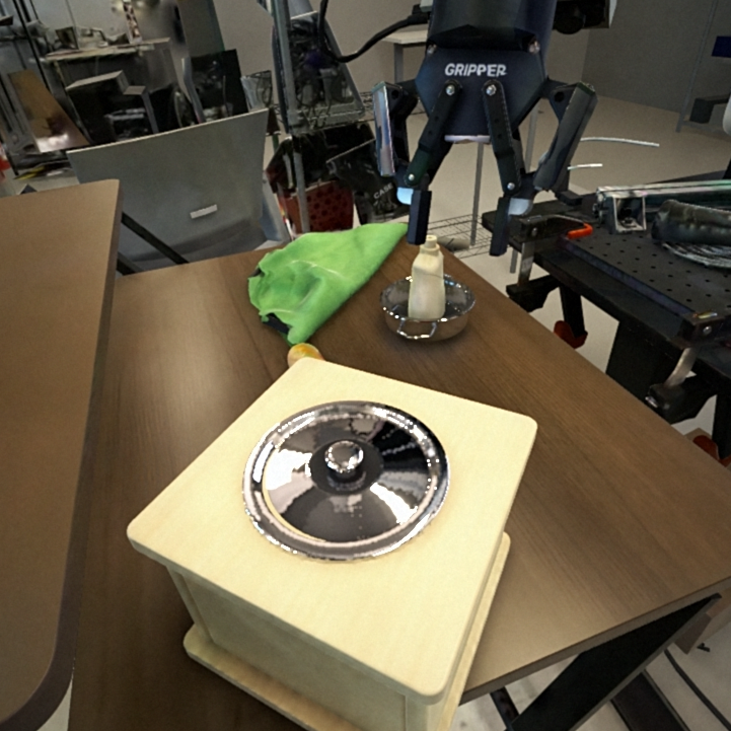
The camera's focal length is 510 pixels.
- the surface at 234,232 rearward offset from the black cylinder at 704,225: 26.5 inches
- true distance the wooden box at 383,629 to the green cloth at 330,265: 22.0 inches
- distance camera to the silver pot lid at 384,460: 9.6 inches
- the silver pot lid at 384,460 to the black cylinder at 704,225 dist: 22.0 inches
